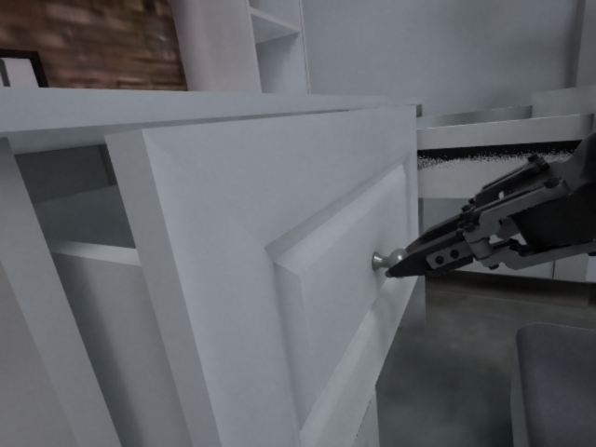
Input: Which is further into the scene, point column 352, row 426 or point column 234, row 155? Format: JSON
Output: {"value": "point column 352, row 426"}
Input: What's the as-the-crow-flies distance from point column 235, row 16 to point column 24, row 99 (centimetres)? Format: JSON
Output: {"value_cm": 82.3}
Input: depth from camera for point column 235, row 16
Give it in centimetres. Format: JSON
Output: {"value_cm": 79.9}
